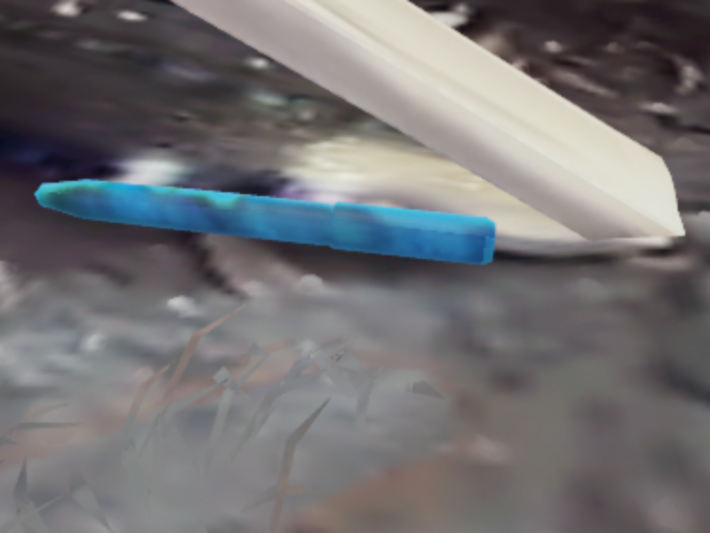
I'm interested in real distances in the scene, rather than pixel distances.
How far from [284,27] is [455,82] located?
0.05 meters

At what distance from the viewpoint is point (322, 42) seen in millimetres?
194

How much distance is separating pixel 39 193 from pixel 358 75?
9.2cm

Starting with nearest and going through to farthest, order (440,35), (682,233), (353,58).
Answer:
(353,58) → (682,233) → (440,35)

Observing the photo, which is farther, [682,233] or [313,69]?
[682,233]

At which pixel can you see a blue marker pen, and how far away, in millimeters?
(459,229), 207 millimeters

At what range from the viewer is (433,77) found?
8.03 inches

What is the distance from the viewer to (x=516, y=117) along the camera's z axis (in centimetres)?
21.9

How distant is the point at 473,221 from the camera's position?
0.21 m

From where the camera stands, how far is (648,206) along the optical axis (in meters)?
0.22

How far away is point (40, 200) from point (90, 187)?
1.5 cm

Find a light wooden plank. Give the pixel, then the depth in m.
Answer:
(370, 59), 0.196 m

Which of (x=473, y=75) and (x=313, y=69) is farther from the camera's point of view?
(x=473, y=75)

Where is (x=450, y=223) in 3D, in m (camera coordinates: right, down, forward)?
(0.024, -0.011, 0.207)

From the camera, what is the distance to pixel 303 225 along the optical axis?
8.28 inches

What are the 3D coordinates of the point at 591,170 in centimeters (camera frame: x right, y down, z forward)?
(6.3, -2.6, 21.9)

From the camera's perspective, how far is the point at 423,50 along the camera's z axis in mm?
219

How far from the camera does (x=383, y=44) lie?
0.20m

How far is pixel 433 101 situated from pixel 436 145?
12 millimetres
